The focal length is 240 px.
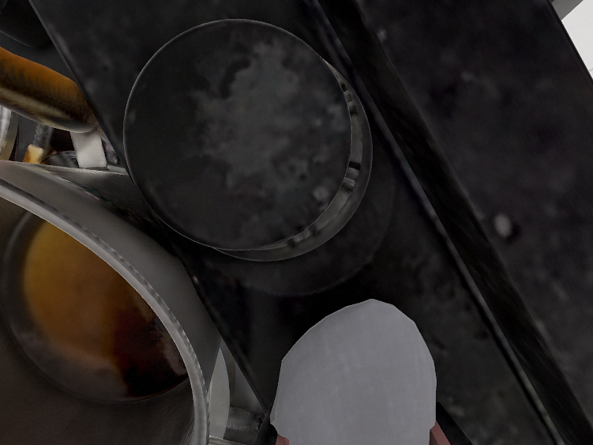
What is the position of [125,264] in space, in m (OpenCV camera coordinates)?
(-0.040, 0.011, 0.064)

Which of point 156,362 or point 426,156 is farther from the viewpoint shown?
point 156,362

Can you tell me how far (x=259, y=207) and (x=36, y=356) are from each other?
0.19m

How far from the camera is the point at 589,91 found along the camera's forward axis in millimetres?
60

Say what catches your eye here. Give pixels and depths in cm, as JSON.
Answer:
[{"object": "round container", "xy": [225, 163], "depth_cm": 7.6}]

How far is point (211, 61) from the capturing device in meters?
0.08

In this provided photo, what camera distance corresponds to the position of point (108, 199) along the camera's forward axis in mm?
94

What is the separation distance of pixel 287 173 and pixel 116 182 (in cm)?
8.7

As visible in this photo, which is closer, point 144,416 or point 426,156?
point 426,156

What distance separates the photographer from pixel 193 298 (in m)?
0.09

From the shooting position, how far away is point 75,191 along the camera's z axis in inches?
3.35

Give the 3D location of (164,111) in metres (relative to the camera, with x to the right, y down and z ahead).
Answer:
(-0.037, -0.032, 0.080)

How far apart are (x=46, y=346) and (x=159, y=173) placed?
166mm

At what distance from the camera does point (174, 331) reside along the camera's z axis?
0.07m

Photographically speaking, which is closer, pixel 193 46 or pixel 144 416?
pixel 193 46

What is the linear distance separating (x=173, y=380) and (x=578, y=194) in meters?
0.21

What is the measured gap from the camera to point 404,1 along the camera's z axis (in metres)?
0.07

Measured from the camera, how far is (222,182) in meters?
0.08
